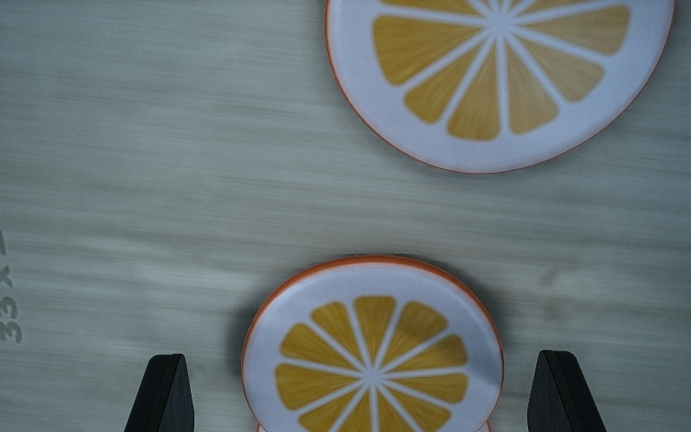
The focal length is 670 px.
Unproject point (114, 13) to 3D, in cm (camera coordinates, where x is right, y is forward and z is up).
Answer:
(-3.9, 11.3, 3.4)

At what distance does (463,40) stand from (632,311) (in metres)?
0.074

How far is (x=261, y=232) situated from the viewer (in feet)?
0.445

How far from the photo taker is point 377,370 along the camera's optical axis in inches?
5.67

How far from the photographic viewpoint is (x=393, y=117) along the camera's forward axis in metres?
0.118

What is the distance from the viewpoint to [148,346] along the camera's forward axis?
0.498 ft

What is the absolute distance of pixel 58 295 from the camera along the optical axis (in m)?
0.145

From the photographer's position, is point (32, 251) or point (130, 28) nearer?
point (130, 28)

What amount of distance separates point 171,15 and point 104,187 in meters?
0.037

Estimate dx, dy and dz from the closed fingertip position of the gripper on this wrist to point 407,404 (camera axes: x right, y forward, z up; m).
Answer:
(0.010, 0.004, -0.011)

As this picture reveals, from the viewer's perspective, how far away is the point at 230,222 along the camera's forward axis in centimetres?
13.5

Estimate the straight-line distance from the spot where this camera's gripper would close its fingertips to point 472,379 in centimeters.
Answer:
2.5

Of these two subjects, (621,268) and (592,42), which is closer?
(592,42)

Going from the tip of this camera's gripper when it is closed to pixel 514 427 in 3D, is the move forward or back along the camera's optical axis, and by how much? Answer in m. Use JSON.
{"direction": "forward", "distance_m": 0.020}

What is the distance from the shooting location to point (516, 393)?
0.158 meters

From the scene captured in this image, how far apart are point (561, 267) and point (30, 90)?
4.25 inches

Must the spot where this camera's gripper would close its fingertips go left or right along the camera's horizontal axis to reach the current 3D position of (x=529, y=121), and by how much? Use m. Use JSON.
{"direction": "right", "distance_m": 0.029}

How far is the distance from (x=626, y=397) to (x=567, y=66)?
0.086 m

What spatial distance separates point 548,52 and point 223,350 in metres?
0.093

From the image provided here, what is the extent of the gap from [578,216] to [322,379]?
6.3 centimetres

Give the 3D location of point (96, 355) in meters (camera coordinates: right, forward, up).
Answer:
(-0.057, 0.153, -0.032)

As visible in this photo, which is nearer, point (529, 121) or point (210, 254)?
point (529, 121)

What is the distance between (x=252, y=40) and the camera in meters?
0.116

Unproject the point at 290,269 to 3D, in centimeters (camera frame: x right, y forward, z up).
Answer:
(-1.2, 14.0, -1.1)

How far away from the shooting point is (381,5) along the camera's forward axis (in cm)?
10.8
